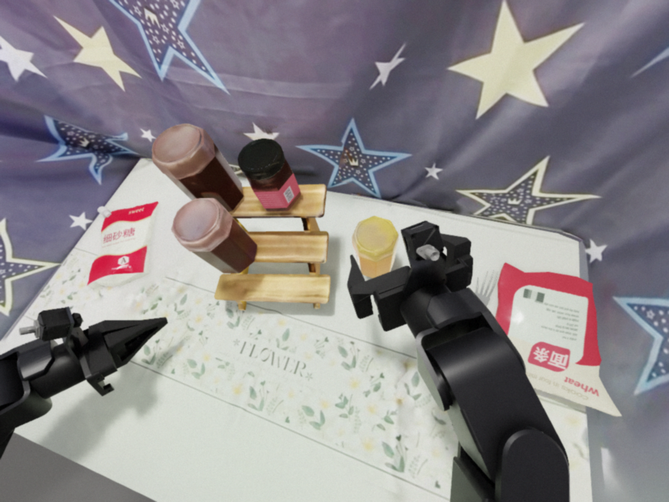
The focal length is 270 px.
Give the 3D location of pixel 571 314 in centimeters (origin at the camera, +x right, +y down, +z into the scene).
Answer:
(35.9, 9.5, 40.5)

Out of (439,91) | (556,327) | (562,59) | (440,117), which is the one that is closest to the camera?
(562,59)

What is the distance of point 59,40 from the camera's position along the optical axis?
42.4 cm

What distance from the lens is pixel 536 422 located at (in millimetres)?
196

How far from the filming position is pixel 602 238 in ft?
1.455

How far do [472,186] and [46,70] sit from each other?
2.556 ft

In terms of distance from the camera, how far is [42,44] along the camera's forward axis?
43.2 centimetres

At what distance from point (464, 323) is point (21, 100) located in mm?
795

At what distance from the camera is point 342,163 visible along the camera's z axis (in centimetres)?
51.0

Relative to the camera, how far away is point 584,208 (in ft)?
1.410

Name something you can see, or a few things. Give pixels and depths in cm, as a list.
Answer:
- tall dark brown jar (221, 187): 36.1 cm
- dark reddish-brown jar (230, 259): 37.3 cm
- wooden tiered shelf (300, 288): 44.6 cm

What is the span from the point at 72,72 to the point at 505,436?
0.790m

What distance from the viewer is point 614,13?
218mm

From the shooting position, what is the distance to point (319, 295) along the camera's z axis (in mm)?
436

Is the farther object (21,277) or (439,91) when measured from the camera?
(21,277)

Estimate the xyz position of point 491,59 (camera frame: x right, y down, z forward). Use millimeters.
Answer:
(165, -202, 282)

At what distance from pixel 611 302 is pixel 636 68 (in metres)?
0.311

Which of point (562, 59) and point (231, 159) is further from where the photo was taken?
point (231, 159)
